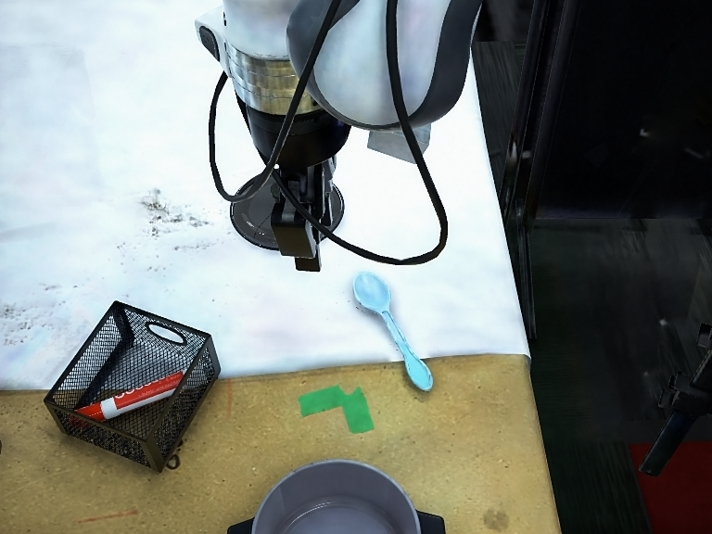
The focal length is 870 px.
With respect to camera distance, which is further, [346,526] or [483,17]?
[483,17]

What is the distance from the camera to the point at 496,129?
215.8 centimetres

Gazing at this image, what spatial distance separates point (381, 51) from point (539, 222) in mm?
1555

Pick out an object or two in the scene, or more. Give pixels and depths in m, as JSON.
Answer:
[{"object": "black mesh basket", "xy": [120, 322], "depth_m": 0.797}]

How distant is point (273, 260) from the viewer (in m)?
0.894

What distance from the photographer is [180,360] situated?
810 millimetres

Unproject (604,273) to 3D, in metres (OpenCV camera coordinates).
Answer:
(0.528, 0.013, 1.842)

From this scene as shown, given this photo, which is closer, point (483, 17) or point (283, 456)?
point (283, 456)

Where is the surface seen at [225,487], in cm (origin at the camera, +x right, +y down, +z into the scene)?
(-10.9, 18.5, 72.7)

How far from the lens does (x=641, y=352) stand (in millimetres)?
1704

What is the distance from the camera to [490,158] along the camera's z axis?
2085 mm

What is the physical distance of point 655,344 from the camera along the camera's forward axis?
171.7 centimetres

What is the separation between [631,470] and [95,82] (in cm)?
110.2

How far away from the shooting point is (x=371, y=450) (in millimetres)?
749

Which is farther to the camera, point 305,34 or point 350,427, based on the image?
point 350,427

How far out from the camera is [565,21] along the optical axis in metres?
1.398

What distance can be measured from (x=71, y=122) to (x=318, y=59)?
675 mm

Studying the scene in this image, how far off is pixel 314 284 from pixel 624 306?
108.8 centimetres
